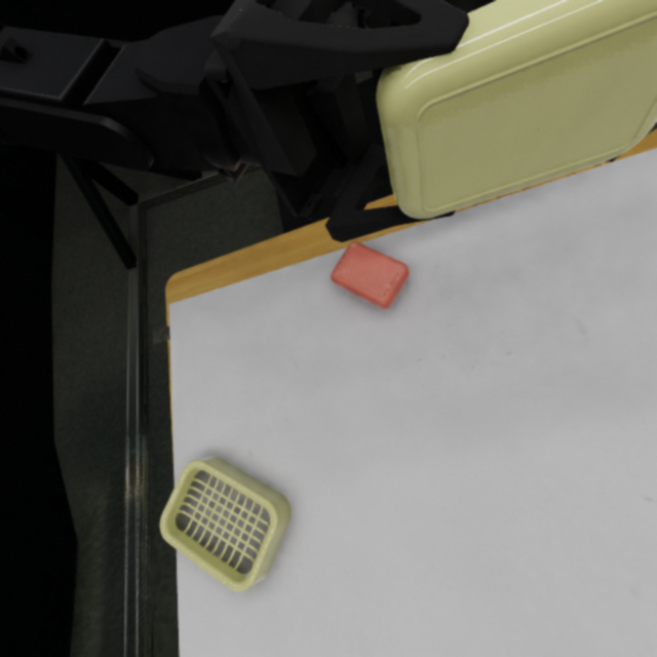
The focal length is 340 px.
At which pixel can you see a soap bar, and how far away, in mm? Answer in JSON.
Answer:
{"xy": [373, 271], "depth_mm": 378}

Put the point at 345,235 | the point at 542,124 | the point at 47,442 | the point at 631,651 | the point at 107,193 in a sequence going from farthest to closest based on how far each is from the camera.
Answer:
the point at 107,193
the point at 47,442
the point at 631,651
the point at 345,235
the point at 542,124

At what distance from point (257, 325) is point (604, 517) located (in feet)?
1.274

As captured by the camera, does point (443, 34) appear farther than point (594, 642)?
No

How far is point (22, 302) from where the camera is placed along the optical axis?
1.380 metres

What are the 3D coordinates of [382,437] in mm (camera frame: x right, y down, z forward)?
(56, 113, 355)

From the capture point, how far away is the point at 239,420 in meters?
0.404

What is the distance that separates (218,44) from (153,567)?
1.337 meters

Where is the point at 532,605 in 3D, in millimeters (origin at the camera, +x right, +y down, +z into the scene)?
(170, 230, 286)

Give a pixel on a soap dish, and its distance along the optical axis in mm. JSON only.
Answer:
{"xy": [268, 497], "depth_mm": 345}

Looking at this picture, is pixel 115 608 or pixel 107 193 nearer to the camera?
pixel 115 608

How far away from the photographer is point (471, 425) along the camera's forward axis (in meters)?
0.335

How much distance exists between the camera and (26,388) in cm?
126.6

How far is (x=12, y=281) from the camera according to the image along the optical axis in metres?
1.385

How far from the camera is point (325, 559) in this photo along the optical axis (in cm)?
33.7

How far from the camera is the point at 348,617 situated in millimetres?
319

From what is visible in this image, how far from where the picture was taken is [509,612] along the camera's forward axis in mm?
288

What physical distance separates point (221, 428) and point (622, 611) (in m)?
0.398

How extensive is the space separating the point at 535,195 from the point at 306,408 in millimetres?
348
